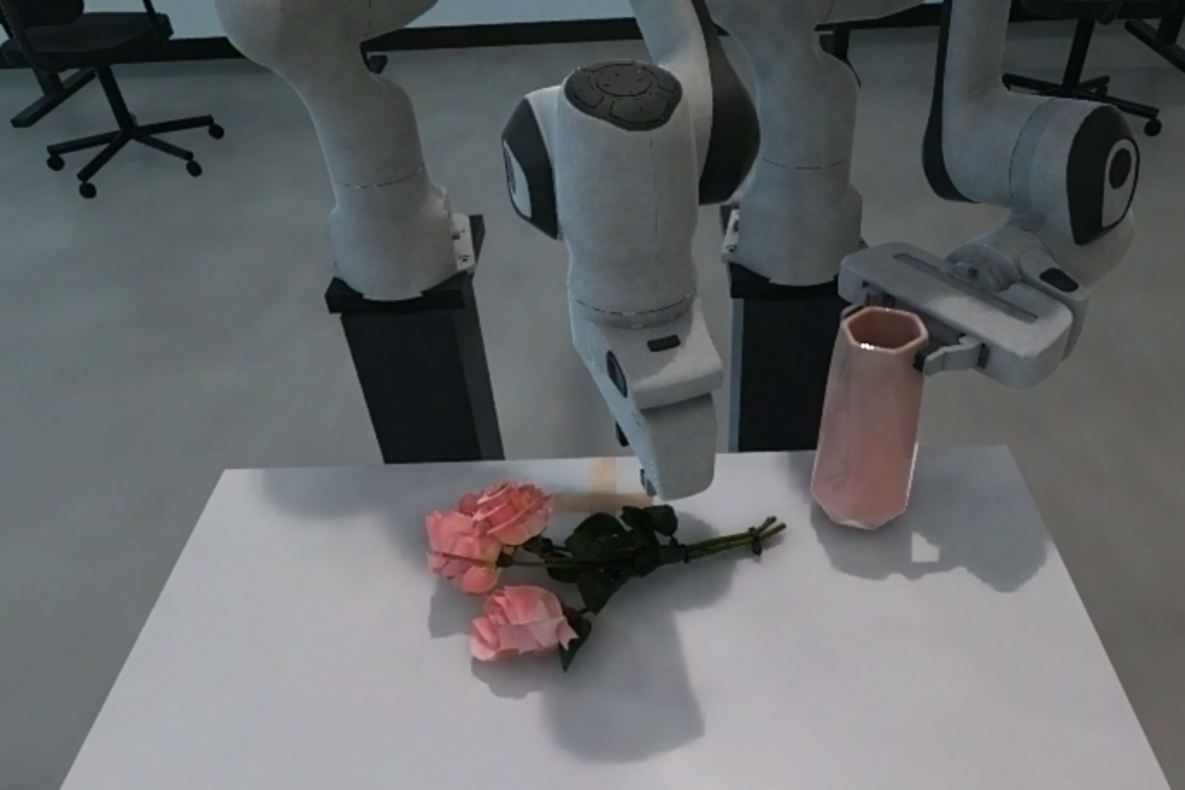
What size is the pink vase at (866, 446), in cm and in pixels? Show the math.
Real span ≈ 19.4 cm
Opposite edges: (854, 525), (888, 309)
Span in the image = sqrt((888 - 854)^2 + (525 - 309)^2) = 219 px
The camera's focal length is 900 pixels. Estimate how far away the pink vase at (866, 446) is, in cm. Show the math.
Distance = focal length * real span / span in the image = 900 * 19.4 / 219 = 79.7 cm
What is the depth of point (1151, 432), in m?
2.04
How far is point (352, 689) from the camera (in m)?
0.72
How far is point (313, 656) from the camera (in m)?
0.75
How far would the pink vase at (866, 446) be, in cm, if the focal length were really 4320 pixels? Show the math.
Distance = focal length * real span / span in the image = 4320 * 19.4 / 219 = 382.7 cm
